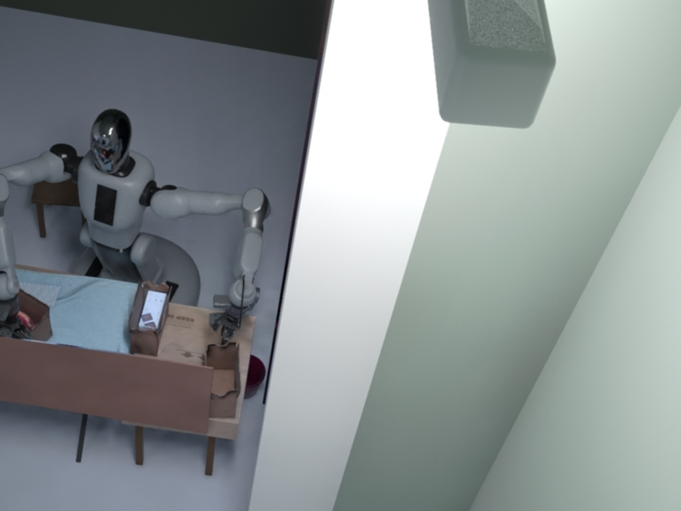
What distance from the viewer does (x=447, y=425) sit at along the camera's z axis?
3.305 meters

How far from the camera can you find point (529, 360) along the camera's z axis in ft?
9.844

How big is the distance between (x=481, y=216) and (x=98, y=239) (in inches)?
86.01

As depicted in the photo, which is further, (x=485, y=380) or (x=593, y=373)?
(x=485, y=380)

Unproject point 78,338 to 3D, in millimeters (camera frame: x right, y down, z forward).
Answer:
(-1019, 322, 4375)

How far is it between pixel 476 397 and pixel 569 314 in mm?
469

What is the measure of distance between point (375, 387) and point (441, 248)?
0.658 m

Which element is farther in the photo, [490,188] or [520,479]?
[520,479]

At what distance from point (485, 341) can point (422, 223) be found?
49.5cm

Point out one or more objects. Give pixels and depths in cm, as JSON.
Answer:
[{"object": "brown cardboard box", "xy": [147, 340], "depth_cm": 424.3}]

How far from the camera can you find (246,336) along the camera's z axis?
4442mm

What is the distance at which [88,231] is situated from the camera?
4.435 m

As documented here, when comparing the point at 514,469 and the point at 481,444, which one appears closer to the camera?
the point at 514,469

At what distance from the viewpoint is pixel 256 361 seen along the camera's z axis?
16.156ft

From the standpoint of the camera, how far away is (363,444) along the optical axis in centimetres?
343.9

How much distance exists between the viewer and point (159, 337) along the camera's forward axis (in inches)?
170.24

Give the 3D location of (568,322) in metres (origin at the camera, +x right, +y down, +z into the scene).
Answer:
(0.576, 0.169, 2.842)

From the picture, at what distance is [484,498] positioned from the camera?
11.500 ft
